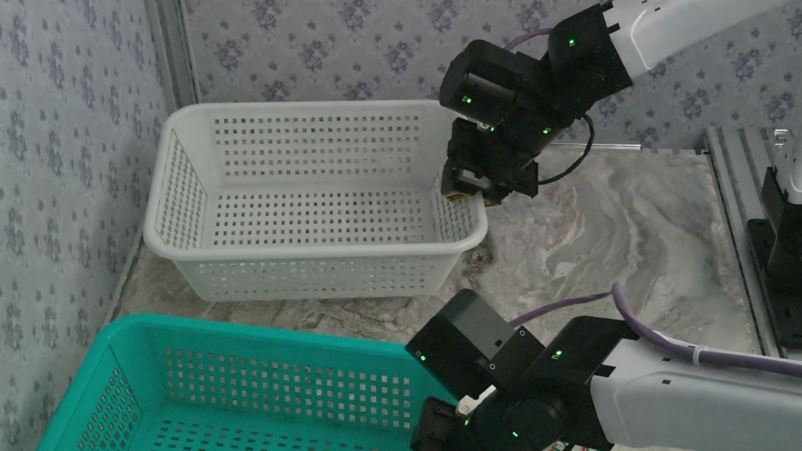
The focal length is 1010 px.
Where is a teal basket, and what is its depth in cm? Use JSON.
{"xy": [146, 355], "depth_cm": 98.6}
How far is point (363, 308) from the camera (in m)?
1.16
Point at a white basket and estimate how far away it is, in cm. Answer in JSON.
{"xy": [191, 261], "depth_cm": 102.7}
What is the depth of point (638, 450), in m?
1.01
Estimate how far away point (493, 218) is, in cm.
126.8
